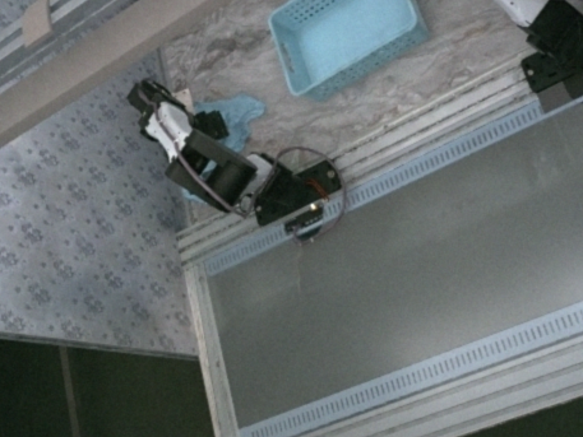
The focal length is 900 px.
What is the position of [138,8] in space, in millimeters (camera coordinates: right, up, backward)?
(-139, 191, -813)

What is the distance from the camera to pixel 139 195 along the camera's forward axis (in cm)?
193.0

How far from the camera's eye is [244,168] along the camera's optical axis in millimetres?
1459

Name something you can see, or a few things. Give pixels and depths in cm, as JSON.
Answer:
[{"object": "light blue plastic basket", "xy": [341, 29], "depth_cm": 185.1}]

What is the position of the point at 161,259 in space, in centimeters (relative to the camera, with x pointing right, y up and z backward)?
(-27.4, -8.6, -190.5)

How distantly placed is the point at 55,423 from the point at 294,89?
1.866 meters

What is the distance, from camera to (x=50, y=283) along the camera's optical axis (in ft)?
5.248

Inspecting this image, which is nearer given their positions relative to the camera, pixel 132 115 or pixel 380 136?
pixel 380 136

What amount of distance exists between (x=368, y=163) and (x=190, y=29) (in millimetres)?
610

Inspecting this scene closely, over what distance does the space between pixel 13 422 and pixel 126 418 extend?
54.5cm

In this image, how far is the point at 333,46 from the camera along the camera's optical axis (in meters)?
1.853

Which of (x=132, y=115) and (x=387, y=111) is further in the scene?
(x=132, y=115)

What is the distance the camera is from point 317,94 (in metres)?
1.804

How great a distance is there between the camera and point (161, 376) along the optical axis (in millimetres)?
2938

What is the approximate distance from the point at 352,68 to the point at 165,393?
1.541 m

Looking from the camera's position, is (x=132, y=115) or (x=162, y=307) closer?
(x=162, y=307)

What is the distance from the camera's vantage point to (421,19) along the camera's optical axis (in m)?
1.724

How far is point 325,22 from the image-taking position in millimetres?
1876
